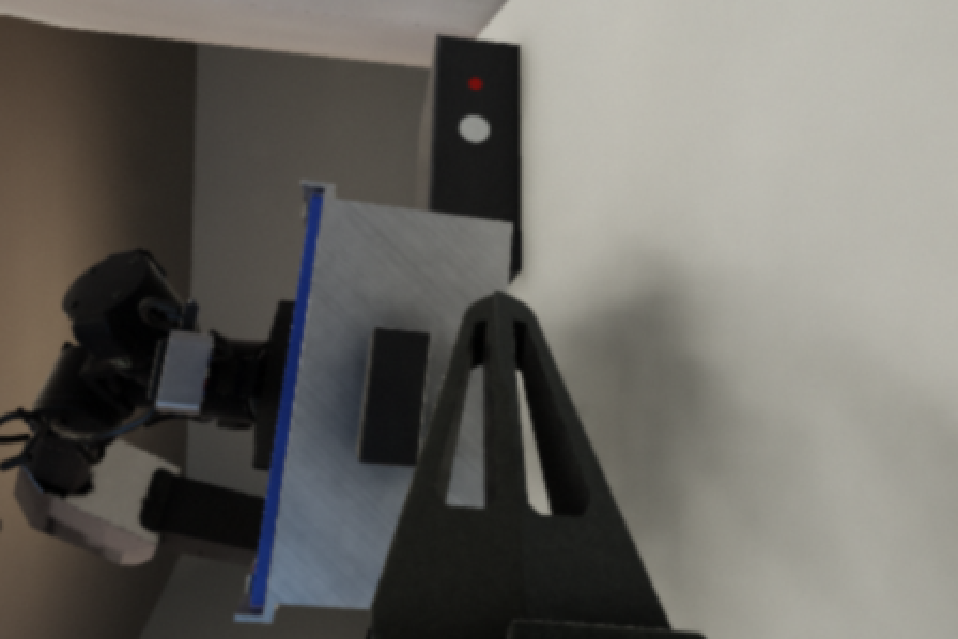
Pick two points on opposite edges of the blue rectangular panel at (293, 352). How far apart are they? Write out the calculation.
True size: about 12.4 cm
Opposite edges: (257, 606), (317, 192)
Size in the image = sqrt((317 - 257)^2 + (606 - 192)^2) = 418 px
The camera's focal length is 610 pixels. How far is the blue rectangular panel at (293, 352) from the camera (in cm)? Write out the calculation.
Distance from the camera = focal length * true size / size in the image = 610 * 12.4 / 418 = 18.1 cm
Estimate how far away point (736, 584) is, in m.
0.181
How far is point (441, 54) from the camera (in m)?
0.530
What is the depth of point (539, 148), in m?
0.451
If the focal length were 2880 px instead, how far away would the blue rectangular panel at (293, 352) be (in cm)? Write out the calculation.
Distance from the camera = focal length * true size / size in the image = 2880 * 12.4 / 418 = 85.4 cm
